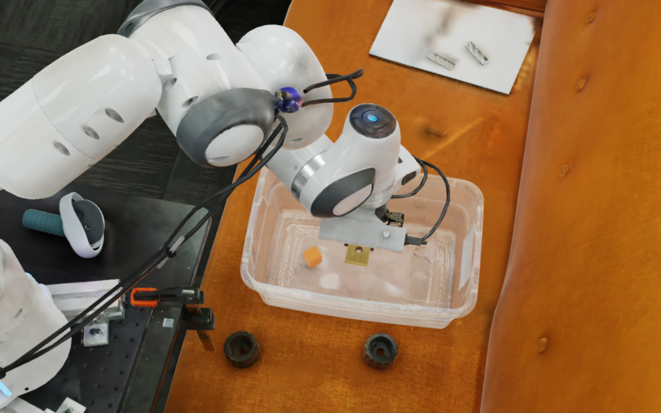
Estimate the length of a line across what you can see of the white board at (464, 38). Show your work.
True span: about 31.0 cm
Opposite edges: (386, 16), (525, 56)
Span in pixels = sqrt((525 - 386)^2 + (56 - 16)^2) = 145 px
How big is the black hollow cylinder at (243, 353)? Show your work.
True span: about 6.5 cm
Opposite edges: (233, 333), (250, 366)
Span in pixels = sqrt((250 - 233)^2 + (366 - 333)^2) = 37 px
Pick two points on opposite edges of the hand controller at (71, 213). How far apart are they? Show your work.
True span: about 7.0 cm
Opposite edges: (60, 236), (81, 196)
Span in pixels = sqrt((81 - 60)^2 + (236 - 196)^2) = 45 px
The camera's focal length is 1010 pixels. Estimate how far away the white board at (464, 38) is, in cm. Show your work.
Distance from the camera = focal length * true span / span in pixels = 1010 * 31.0 / 145 = 215.9 cm
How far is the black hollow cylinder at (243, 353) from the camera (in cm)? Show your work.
Distance from the camera = focal length * true span / span in pixels = 1010 * 6.5 / 37 = 177.4 cm
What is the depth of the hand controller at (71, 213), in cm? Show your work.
Distance from the camera = focal length * true span / span in pixels = 1010 * 7.0 / 45 = 157.1 cm
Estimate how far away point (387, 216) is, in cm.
164.7
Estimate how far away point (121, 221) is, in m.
1.577
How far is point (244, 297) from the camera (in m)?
1.838
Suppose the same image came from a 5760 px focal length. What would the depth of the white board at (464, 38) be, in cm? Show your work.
Distance from the camera = focal length * true span / span in pixels = 5760 * 31.0 / 145 = 1231.4 cm
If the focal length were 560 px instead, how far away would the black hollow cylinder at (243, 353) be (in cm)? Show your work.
Distance from the camera = focal length * true span / span in pixels = 560 * 6.5 / 37 = 98.4 cm
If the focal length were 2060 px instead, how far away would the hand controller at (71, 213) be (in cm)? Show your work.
Distance from the camera = focal length * true span / span in pixels = 2060 * 7.0 / 45 = 320.4 cm
